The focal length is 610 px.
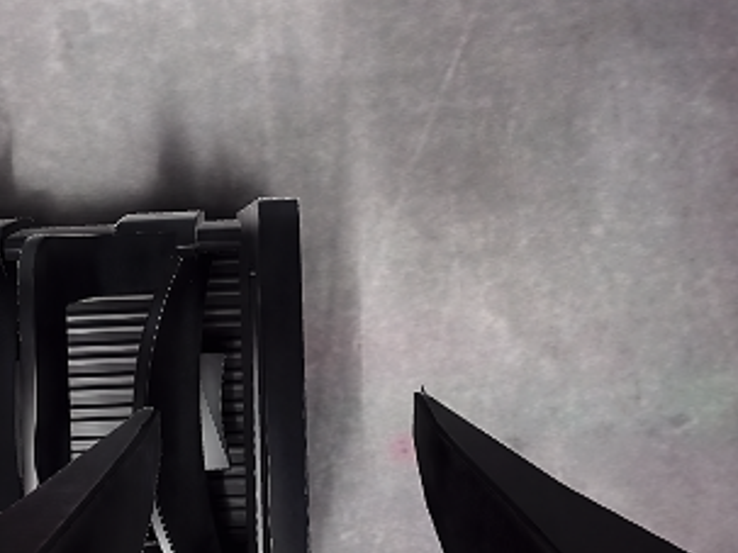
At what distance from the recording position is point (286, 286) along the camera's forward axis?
0.116 metres

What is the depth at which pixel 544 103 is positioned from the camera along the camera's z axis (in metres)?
0.204

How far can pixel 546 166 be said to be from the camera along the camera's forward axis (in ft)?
0.674

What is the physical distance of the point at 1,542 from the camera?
0.073 meters

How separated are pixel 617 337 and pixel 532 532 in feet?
0.475

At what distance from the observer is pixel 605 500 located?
0.705ft

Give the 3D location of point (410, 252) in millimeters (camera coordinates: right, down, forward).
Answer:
(12, -9, 200)

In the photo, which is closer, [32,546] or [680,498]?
[32,546]

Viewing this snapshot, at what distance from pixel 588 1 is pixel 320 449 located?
170 millimetres

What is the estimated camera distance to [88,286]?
0.137 m

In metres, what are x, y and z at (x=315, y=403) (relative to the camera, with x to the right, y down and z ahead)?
(-0.019, 0.040, 0.198)

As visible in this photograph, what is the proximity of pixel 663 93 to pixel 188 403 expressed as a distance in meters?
0.180

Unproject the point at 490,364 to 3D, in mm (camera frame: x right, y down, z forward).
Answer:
(37, 27, 207)

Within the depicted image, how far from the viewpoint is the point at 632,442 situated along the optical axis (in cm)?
21.5

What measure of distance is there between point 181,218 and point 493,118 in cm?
10.6

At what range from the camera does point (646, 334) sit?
0.702ft

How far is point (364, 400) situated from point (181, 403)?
0.194 ft

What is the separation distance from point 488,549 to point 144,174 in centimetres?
14.6

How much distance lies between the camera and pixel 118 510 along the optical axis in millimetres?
92
